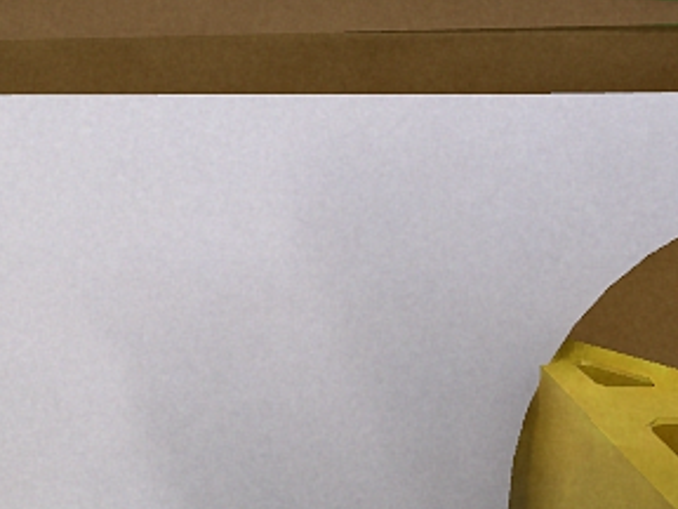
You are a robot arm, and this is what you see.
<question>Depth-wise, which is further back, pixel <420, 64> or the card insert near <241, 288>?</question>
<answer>pixel <420, 64></answer>
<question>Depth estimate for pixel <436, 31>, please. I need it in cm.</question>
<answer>18 cm</answer>
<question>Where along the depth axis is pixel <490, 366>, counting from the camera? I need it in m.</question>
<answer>0.09 m</answer>
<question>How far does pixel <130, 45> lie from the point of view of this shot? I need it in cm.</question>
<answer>18 cm</answer>
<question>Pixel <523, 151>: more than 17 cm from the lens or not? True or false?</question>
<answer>false</answer>
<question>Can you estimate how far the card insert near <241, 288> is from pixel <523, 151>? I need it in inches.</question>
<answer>1 in</answer>
